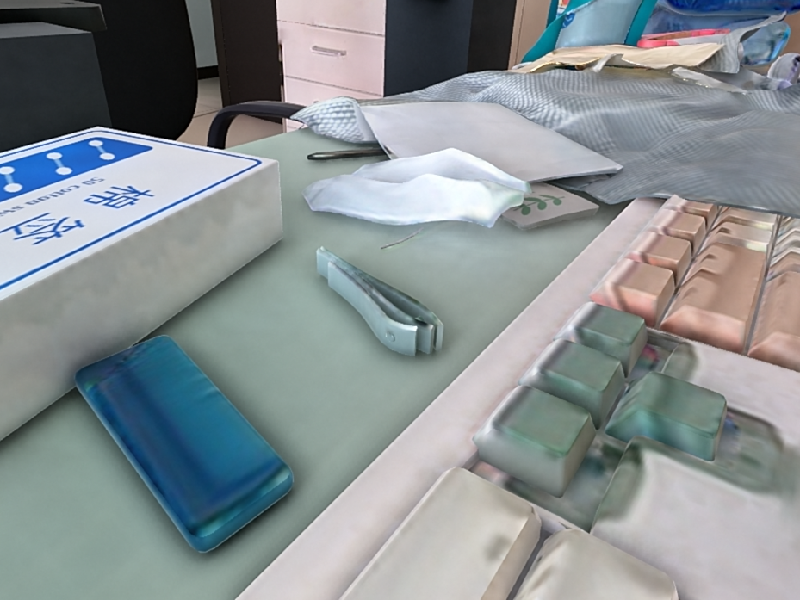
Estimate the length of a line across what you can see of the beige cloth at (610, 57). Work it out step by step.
Physical span ≈ 16.7 cm
Edge pixels: (533, 61), (715, 52)
Span in the image = √((715 - 533)² + (61 - 52)²) = 182 px
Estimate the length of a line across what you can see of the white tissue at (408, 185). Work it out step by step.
Physical span ≈ 8.9 cm
Edge pixels: (311, 183), (531, 189)
Span in the image = √((531 - 311)² + (189 - 183)²) = 220 px
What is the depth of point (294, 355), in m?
0.14
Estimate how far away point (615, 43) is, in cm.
53.6
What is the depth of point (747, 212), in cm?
19.0
